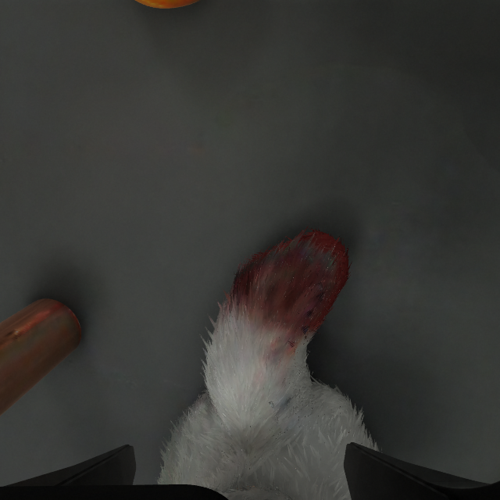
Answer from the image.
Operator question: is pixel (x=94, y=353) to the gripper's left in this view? Yes.
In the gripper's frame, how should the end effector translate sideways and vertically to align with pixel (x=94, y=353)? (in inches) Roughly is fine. 4 inches left, then 3 inches down.
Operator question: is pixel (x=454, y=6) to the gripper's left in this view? No.
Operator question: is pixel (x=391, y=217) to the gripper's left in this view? No.
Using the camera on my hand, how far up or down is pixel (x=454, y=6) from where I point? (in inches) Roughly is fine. 6 inches up.
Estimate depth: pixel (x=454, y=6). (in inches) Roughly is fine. 8 inches.
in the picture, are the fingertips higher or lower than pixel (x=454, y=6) Lower.
